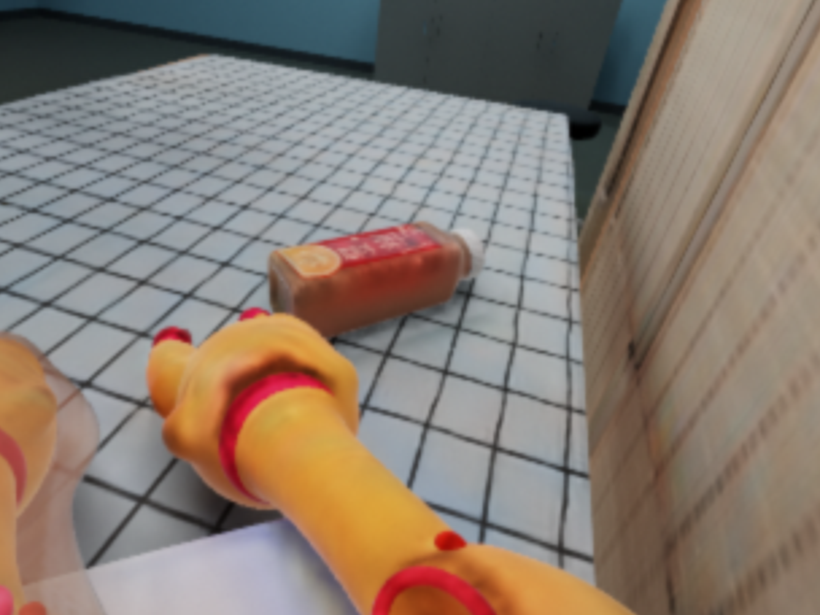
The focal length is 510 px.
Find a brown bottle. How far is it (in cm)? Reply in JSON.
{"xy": [335, 287], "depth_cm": 31.7}
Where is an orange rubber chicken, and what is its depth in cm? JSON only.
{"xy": [214, 397], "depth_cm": 17.1}
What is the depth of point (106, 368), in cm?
30.2
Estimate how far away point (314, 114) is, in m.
0.76
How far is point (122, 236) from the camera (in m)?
0.42
